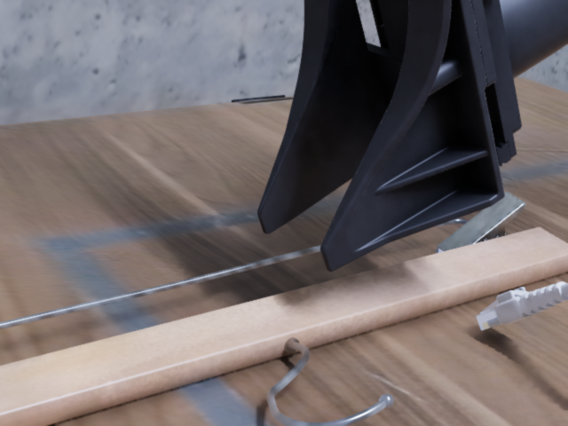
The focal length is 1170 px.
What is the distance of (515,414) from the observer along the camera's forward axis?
0.441 meters

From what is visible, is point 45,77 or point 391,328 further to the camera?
point 45,77

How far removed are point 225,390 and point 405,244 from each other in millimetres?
183

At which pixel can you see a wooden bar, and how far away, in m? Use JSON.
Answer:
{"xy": [221, 335], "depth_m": 0.467}

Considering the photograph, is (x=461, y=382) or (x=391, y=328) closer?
(x=461, y=382)

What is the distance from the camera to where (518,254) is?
562mm

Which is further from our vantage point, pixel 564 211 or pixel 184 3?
pixel 184 3

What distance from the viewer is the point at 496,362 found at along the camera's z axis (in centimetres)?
48.2

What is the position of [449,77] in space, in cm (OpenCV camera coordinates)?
(6.4, -5.3, 45.7)

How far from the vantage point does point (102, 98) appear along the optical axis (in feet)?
2.699

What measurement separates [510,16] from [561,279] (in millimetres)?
145

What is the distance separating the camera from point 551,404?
1.477ft

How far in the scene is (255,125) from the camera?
0.808 meters

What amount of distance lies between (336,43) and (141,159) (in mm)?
251

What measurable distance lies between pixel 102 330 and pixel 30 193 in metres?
0.185

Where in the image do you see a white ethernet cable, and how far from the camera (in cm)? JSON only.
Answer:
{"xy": [511, 307], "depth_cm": 48.6}

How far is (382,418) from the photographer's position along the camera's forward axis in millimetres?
435

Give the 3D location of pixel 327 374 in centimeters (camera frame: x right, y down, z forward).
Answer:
(1.7, 6.4, 46.6)

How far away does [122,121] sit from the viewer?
2.646 feet
